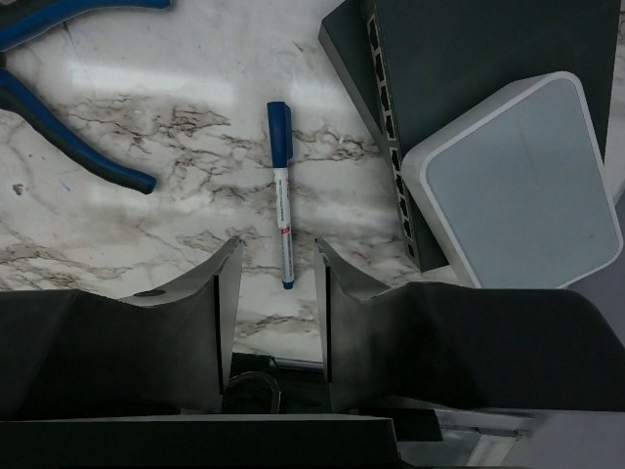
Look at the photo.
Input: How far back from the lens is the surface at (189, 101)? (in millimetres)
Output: 166
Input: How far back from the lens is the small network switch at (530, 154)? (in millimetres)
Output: 118
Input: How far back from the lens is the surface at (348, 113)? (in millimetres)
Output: 177
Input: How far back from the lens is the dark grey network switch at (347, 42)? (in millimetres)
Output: 139
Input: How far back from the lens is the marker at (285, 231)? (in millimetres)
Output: 194
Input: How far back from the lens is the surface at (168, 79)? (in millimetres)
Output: 161
